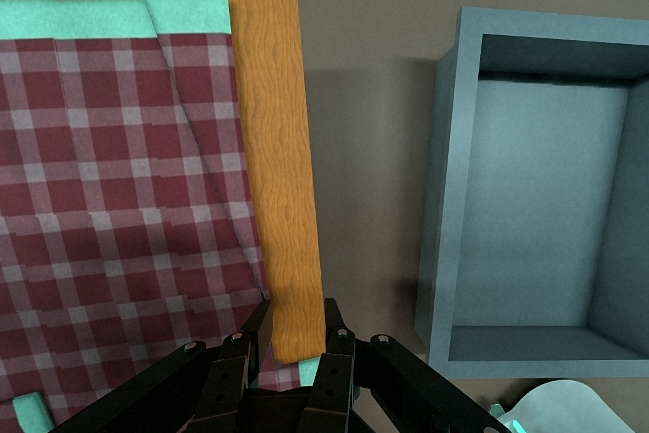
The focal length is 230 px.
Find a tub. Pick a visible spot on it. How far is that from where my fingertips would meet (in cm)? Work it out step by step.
Where the fingertips would meet: at (298, 314), depth: about 15.7 cm
Tub: at (560, 234), depth: about 31.6 cm
Forward = object depth - fingertip depth = 31.6 - 15.7 = 15.9 cm
Right of the fingertips: about 33.7 cm
Down from the fingertips: about -3.8 cm
Total distance = sqrt(forward^2 + right^2 + down^2) = sqrt(15.9^2 + 33.7^2 + (-3.8)^2) = 37.5 cm
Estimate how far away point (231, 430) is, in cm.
5.9
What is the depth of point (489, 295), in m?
0.322
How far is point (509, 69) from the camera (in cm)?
28.0
